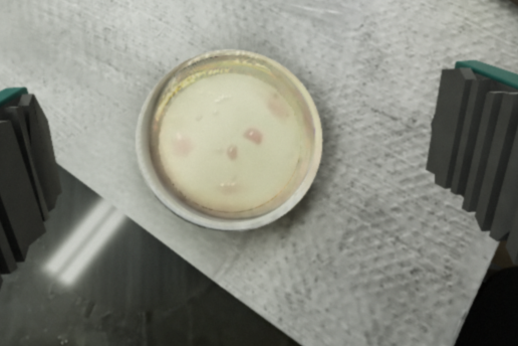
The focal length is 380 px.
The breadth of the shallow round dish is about 63 mm.
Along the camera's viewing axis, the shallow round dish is 132 mm out.
